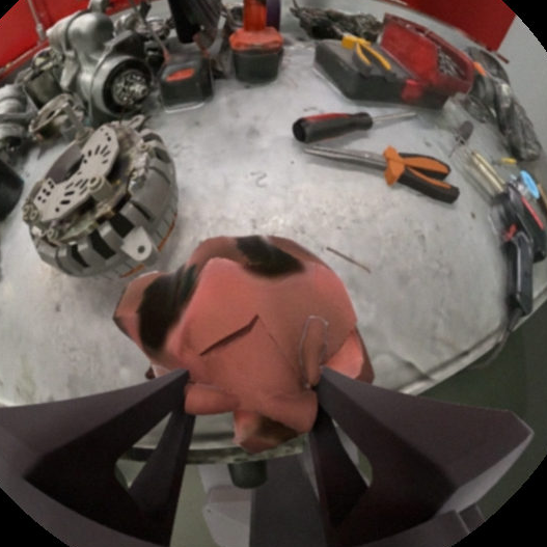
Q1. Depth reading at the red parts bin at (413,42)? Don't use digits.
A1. Nineteen centimetres.

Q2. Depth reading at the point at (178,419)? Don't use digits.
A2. Seven centimetres.

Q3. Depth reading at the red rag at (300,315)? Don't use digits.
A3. Eight centimetres.

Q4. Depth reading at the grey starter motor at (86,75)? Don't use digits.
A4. Sixteen centimetres.

